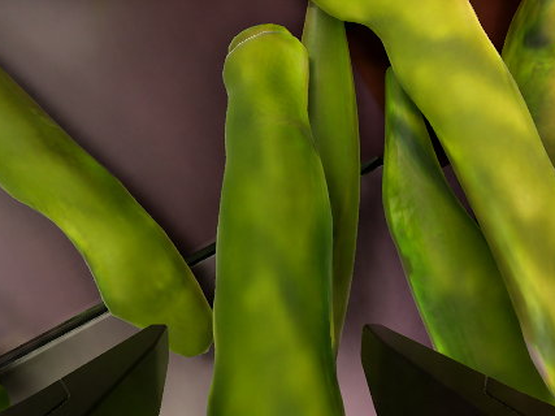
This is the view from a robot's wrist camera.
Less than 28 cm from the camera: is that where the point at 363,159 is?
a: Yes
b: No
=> a
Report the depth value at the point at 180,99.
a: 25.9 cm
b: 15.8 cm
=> b
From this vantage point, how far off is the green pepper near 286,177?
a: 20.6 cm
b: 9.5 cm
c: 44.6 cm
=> b
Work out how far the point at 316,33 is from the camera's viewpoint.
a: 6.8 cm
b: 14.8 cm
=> b
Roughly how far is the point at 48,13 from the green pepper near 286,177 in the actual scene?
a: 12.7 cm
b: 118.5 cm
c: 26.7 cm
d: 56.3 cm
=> a
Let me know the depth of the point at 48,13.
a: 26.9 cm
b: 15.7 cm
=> b
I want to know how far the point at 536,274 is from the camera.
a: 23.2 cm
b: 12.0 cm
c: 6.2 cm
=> b
